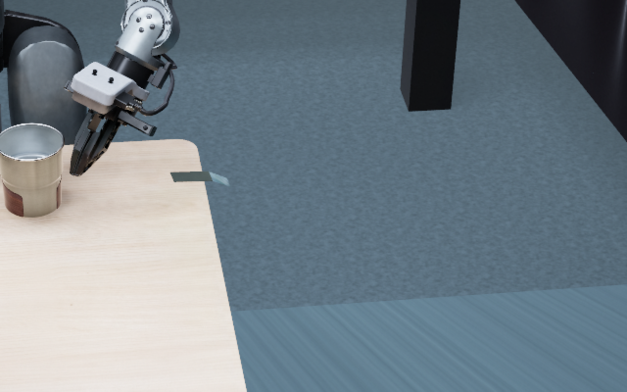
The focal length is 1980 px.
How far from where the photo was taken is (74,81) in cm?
207.8

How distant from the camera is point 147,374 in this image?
204.2 cm

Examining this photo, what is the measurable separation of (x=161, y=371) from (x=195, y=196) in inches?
12.70

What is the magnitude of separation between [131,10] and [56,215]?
0.275 meters

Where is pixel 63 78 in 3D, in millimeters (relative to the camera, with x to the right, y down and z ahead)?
(-309, -144, 2447)

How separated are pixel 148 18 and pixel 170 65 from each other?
5.8 centimetres

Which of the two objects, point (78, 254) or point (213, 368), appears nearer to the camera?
point (213, 368)

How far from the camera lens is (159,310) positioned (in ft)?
6.996

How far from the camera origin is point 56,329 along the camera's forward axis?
209.8cm

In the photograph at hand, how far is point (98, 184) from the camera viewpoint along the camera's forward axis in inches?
91.56

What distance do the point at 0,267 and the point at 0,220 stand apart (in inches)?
3.48

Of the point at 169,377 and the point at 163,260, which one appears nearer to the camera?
the point at 169,377

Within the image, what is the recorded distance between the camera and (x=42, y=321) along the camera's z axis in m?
2.108

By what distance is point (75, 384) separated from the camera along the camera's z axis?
2.025 m

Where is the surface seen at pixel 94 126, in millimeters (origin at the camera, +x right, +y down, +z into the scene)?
(-239, -75, 2167)

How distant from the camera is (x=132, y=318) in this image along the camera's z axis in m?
2.118

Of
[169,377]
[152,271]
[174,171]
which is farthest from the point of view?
[174,171]

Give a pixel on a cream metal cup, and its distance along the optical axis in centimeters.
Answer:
[37,146], 228.9 centimeters
